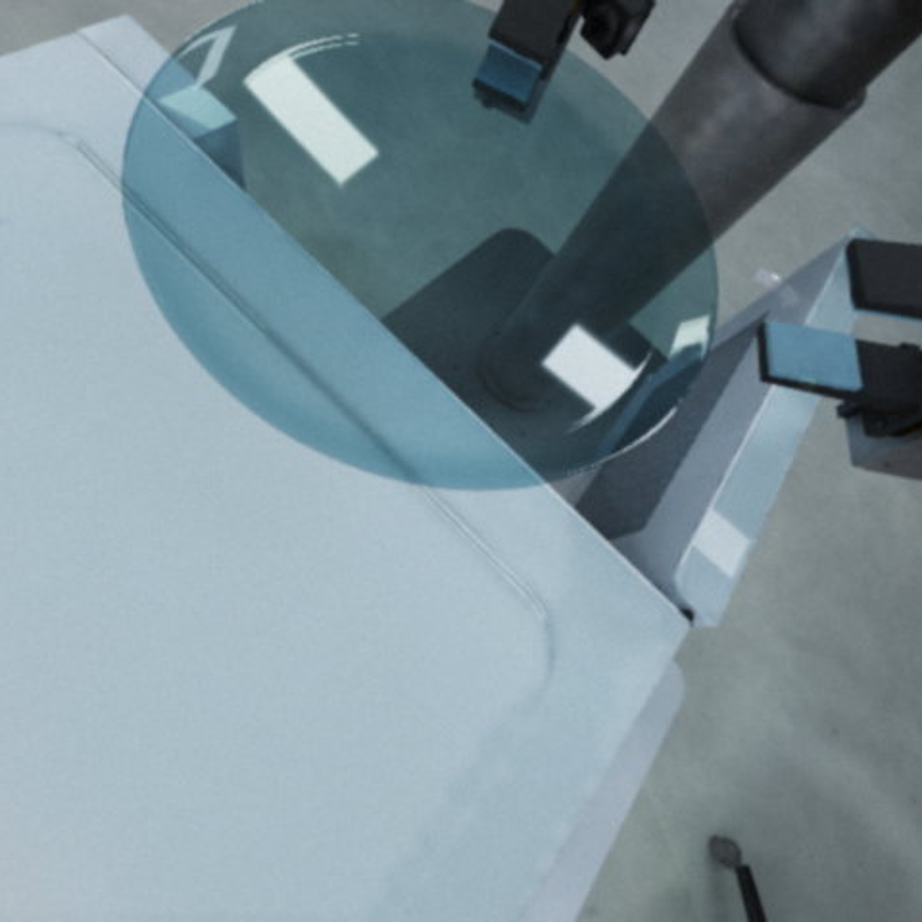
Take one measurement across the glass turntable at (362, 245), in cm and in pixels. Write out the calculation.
Physical span ~ 24.4 cm
Edges: (132, 245), (712, 245)
Span in the image = 712 - 132 = 580 px
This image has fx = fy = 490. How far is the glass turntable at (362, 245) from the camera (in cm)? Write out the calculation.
Distance from the camera = focal length * physical span / span in the image = 490 * 24.4 / 580 = 20.6 cm
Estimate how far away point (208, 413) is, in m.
0.212
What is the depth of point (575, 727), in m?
0.205
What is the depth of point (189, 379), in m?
0.215
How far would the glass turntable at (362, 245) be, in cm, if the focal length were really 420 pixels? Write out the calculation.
Distance from the camera = focal length * physical span / span in the image = 420 * 24.4 / 580 = 17.7 cm
